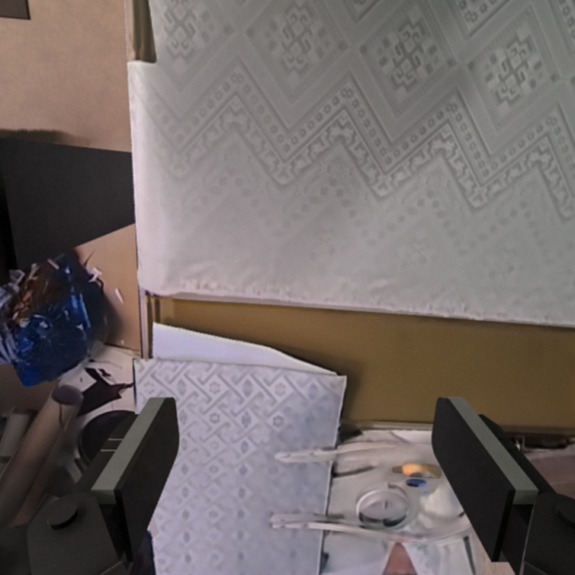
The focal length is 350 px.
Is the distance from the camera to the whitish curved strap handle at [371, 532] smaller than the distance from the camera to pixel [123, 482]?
no

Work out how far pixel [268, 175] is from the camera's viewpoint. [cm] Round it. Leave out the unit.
37

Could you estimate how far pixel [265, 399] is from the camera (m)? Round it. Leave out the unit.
0.45

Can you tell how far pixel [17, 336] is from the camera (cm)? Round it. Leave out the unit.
115

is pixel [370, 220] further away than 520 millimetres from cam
no

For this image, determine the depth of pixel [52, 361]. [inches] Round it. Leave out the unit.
47

